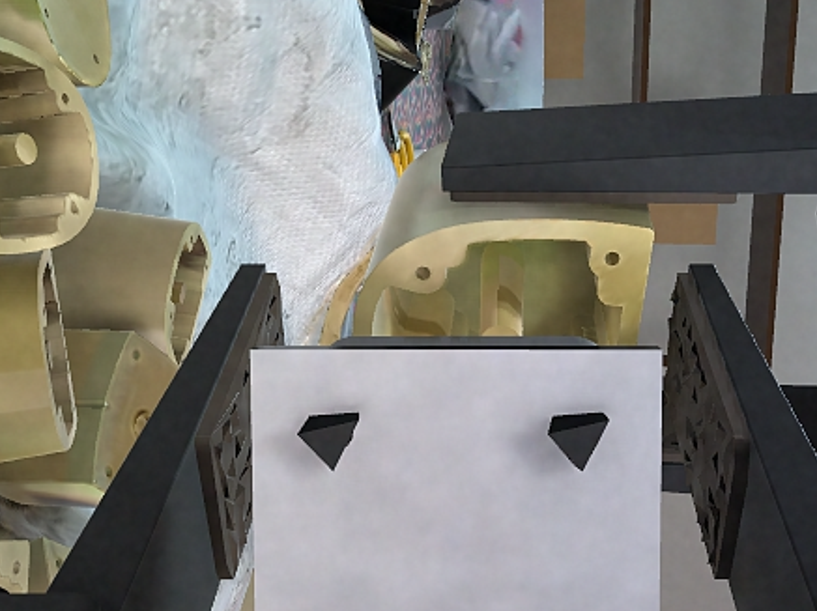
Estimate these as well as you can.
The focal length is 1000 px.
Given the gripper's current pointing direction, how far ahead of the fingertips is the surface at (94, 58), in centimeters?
Roughly 10.4 cm.
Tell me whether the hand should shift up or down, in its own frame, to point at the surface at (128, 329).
You'd move down.
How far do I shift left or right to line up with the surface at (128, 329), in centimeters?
It's 10.7 cm to the left.
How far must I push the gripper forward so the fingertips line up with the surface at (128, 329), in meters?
Roughly 0.110 m ahead of the tips.
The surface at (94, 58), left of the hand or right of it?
Should be left.
